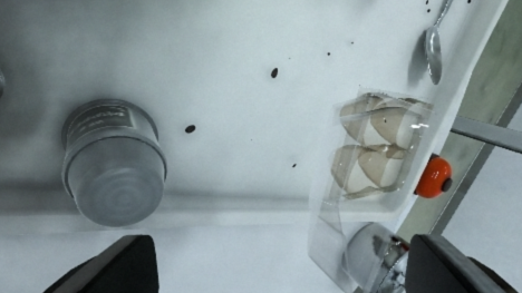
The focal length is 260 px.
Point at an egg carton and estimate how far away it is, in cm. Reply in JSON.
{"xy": [375, 134], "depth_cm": 10.7}
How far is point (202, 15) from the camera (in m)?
0.152
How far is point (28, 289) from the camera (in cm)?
16.1
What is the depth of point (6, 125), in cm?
12.4
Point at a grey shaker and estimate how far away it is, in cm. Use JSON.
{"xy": [121, 189], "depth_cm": 9.6}
